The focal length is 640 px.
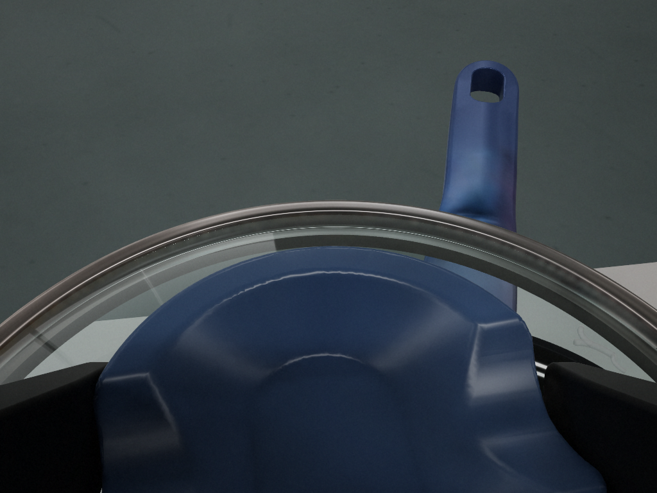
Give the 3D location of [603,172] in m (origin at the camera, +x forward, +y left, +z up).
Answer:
(1.608, -0.692, 0.186)

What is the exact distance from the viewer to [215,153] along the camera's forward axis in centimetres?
166.1

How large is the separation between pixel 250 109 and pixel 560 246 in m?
0.917

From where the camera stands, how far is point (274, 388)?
88 mm

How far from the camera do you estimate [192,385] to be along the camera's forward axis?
0.272 feet

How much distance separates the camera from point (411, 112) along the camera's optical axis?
1796mm

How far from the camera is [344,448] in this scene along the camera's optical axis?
8.2 cm

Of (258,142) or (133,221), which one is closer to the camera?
(133,221)

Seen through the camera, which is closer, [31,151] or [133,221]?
[133,221]

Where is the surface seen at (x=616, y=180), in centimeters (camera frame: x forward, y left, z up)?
(158.6, -71.4, 16.5)

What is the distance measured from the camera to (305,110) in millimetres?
1802

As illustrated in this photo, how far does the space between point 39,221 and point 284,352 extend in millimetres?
1536

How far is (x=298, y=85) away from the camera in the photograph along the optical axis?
1.899 meters

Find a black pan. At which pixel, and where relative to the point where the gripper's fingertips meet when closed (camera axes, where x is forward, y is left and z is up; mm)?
[475,178], offset (165, -60, 49)

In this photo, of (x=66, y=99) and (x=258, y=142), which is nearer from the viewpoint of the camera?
(x=258, y=142)

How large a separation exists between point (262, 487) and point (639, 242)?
1523mm

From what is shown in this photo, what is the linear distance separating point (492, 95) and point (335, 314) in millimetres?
1883

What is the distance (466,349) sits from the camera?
8.5 centimetres
